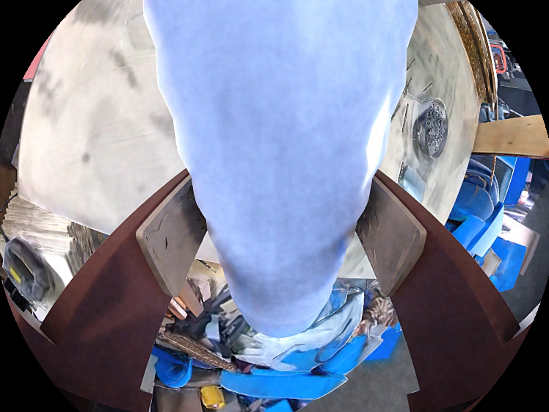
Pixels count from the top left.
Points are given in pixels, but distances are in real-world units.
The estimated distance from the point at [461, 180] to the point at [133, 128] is 84.6 cm.
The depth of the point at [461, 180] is 45.6 cm.
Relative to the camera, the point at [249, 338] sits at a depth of 103.8 cm.
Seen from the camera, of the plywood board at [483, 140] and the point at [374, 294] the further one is the point at [374, 294].
